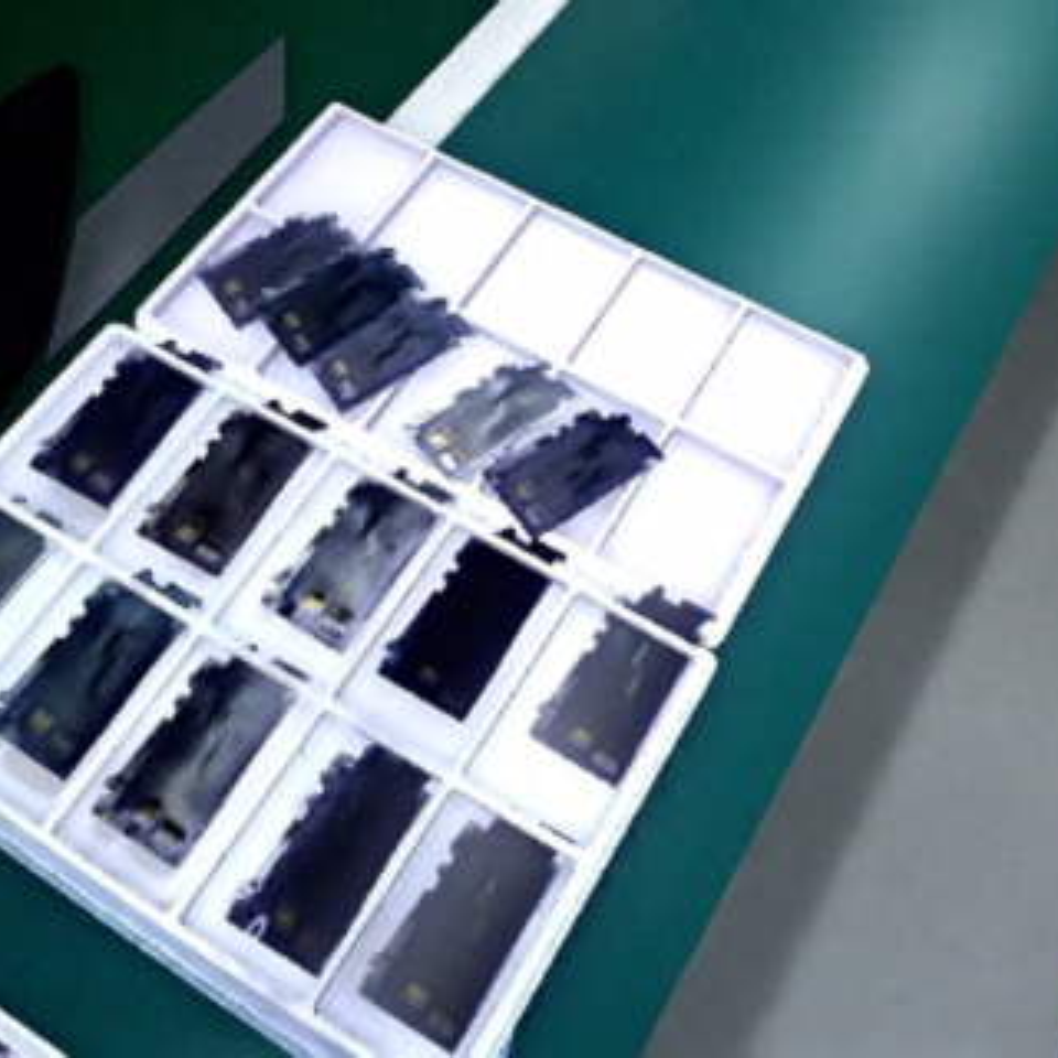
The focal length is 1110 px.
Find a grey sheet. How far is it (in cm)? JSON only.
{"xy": [170, 173], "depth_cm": 76.8}
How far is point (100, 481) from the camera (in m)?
0.63
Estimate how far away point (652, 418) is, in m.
0.67
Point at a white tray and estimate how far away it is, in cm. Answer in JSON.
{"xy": [543, 282], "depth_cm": 71.9}
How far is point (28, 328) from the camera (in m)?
0.71
